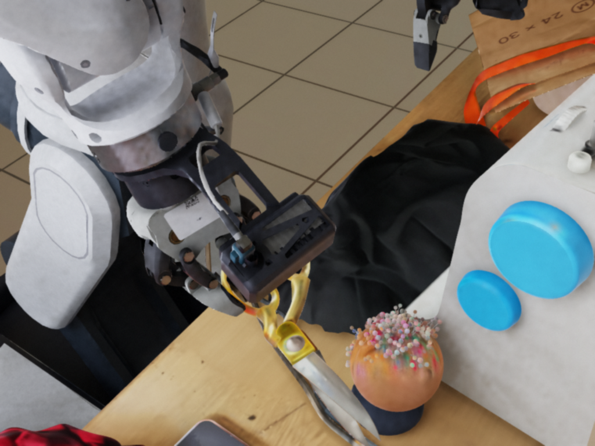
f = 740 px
> what is distance of the pincushion @ (388, 347) to the camera
Give it in mm. Number only.
610
> what is distance of the gold handled scissors @ (331, 383) to the camera
Give it in mm. Number only.
509
> what is distance of point (440, 209) to the camera
Give it in mm. Number only.
830
> what is distance of point (566, 384) to the camera
Give it in mm. Number only.
573
> what is distance of point (507, 104) to the camera
Give it in mm. Number only.
915
> what is distance of point (135, 33) to the camera
Give it in mm. Number only.
404
> Which is further into the scene, point (561, 395) or point (581, 32)?
point (581, 32)
